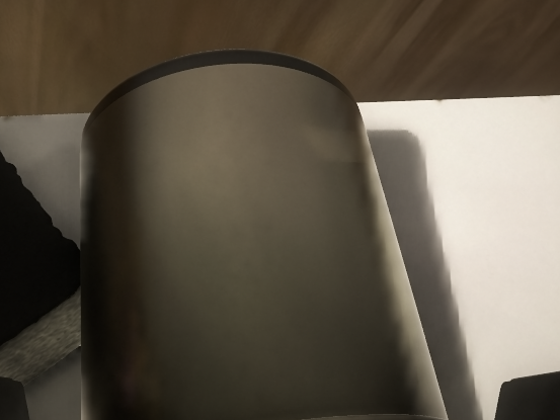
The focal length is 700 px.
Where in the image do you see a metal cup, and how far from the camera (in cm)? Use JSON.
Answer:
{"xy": [265, 383], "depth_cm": 9.5}

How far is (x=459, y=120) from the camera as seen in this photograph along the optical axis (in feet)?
0.631

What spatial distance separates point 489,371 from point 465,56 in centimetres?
54.2

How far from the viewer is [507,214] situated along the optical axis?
0.590ft

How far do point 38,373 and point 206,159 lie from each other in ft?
0.240

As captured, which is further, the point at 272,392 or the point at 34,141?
the point at 34,141

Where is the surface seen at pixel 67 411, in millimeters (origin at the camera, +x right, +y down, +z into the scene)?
(-47, 45, 154)

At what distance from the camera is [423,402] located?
4.15 inches

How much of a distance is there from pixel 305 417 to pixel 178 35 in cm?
58.0

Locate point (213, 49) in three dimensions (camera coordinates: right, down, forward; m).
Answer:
(-0.062, -0.150, 0.653)

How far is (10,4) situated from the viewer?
0.598m

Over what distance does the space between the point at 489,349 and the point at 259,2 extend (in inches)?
18.87

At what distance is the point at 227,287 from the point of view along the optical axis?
10.2cm

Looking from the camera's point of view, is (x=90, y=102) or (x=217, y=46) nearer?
(x=217, y=46)

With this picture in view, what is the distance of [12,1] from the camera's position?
0.594 metres

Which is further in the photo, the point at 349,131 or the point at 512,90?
the point at 512,90

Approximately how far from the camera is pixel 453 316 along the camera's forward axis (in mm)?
167

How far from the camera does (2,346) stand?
0.438 ft
